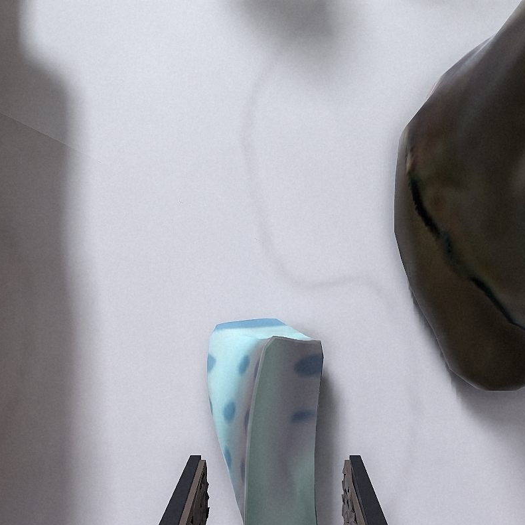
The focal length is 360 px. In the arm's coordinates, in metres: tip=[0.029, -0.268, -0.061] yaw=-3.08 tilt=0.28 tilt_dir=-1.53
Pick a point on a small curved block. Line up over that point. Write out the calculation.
Small curved block: pixel (271, 473)
Where the gripper would land: (275, 478)
Error right in the image ≈ -0.002 m
Error up in the image ≈ 0.002 m
Image right, in the arm's axes = (cos(yaw), sin(yaw)) = (cos(-3.08), sin(-3.08)) = (-0.998, -0.062)
Image up, in the arm's axes = (-sin(yaw), cos(yaw)) = (0.062, -0.998)
Move = error right × image right + error up × image up = -0.002 × (-0.998, -0.062) + 0.002 × (0.062, -0.998) = (0.002, -0.002) m
New position = tip + move = (0.029, -0.268) + (0.002, -0.002) = (0.031, -0.270) m
Length of the move = √(0.002² + (-0.002)²) = 0.003 m
Lined up before the move (within 0.02 m)? 0.003 < 0.02, so yes
